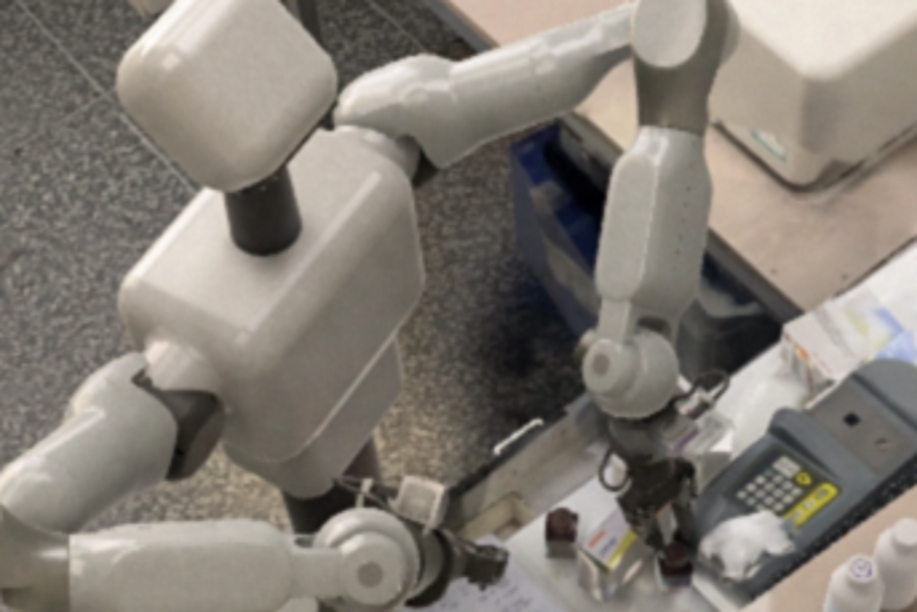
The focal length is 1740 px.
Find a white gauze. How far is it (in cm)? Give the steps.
Position in the image: (763, 533)
Edge pixels: (708, 565), (785, 518)
Size in the image = sqrt((785 - 708)**2 + (565 - 518)**2) = 90 px
True size ~ 10.1 cm
Depth = focal length * true size / size in the image = 1740 * 10.1 / 90 = 195.3 cm
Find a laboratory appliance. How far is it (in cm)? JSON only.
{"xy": [814, 86], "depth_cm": 216.9}
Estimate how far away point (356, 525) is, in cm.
147.8
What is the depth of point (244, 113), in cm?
145.1
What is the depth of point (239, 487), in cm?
319.7
